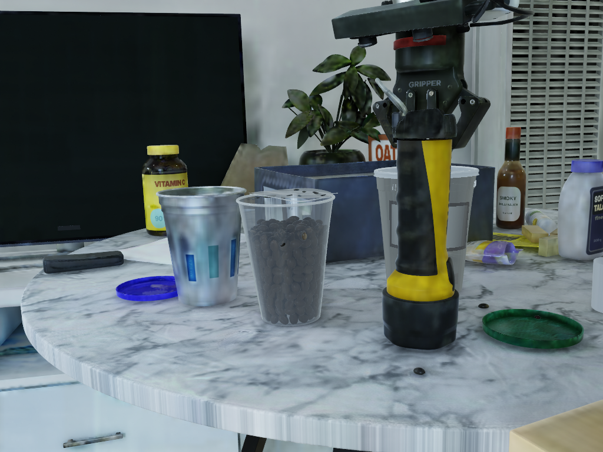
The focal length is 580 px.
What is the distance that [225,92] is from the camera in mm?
1535

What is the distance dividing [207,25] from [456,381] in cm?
130.5

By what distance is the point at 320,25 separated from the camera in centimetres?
180.5

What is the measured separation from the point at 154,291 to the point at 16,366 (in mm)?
853

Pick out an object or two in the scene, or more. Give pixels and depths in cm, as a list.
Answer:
- brown sauce bottle [514, 193]: 100.9 cm
- green lid [555, 333]: 51.7 cm
- potted plant [332, 136]: 147.7 cm
- silver cup [214, 210]: 60.2 cm
- black remote [59, 263]: 79.0 cm
- small packet [508, 249]: 78.0 cm

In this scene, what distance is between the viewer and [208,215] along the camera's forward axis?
60.2 cm

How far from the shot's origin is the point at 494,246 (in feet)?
2.51

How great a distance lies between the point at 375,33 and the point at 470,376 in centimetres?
33.1

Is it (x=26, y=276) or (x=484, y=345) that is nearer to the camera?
(x=484, y=345)

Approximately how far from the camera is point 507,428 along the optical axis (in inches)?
14.45

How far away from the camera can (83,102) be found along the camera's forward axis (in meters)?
1.47

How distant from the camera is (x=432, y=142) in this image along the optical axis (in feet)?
1.53

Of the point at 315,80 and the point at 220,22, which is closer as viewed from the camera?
the point at 220,22

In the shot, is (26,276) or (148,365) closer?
(148,365)

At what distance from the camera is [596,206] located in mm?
778

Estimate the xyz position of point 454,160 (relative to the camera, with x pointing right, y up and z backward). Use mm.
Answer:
(525, 225, -1985)

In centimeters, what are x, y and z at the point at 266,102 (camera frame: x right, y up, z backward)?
(-10.9, 38.4, -180.5)

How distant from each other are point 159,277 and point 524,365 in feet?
1.48
